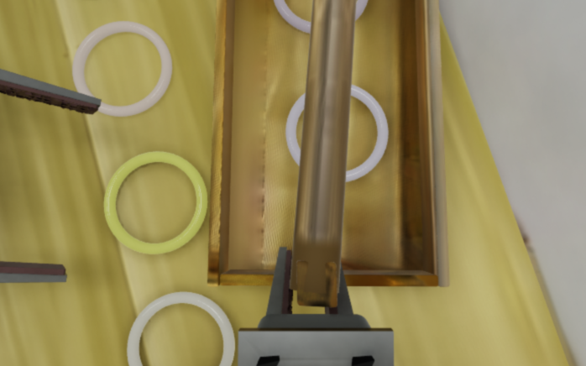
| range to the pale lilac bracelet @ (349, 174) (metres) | 0.274 |
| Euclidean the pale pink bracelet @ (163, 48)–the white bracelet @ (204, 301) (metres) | 0.184 |
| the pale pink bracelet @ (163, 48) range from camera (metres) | 0.295 |
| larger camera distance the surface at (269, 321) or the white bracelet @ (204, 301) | white bracelet @ (204, 301) |
